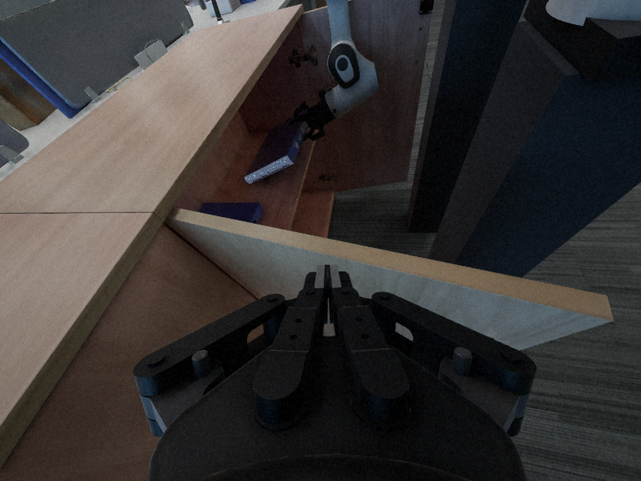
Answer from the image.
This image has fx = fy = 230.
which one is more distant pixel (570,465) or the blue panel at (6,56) the blue panel at (6,56)
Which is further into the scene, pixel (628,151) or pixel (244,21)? pixel (244,21)
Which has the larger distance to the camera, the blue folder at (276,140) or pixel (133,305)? the blue folder at (276,140)
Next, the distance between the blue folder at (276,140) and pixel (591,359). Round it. 140 centimeters
